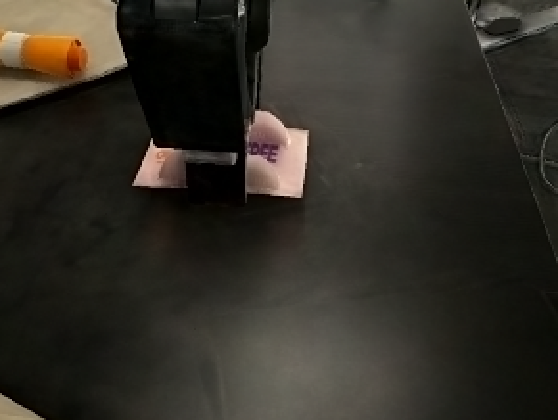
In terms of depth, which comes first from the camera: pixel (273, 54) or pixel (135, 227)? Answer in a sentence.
Between pixel (135, 227) and pixel (273, 54), the nearer to the camera turns out to be pixel (135, 227).

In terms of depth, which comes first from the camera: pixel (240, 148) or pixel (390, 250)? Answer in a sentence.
Between pixel (390, 250) and pixel (240, 148), the nearer to the camera turns out to be pixel (240, 148).

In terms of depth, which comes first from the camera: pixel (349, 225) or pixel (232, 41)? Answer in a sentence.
Between pixel (232, 41) and pixel (349, 225), the nearer to the camera turns out to be pixel (232, 41).

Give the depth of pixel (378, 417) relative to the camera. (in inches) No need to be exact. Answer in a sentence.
Pixel (378, 417) sits 8 inches from the camera.

